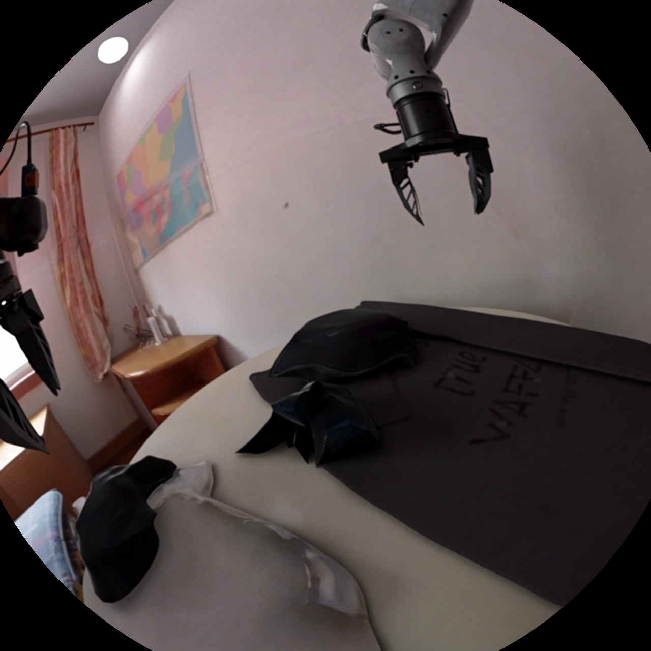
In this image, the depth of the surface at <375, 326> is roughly thirty-six centimetres.
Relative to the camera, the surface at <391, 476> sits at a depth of twenty-one centimetres.
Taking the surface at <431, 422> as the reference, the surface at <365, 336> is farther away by ten centimetres.
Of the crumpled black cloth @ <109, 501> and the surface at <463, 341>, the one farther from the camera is the surface at <463, 341>.
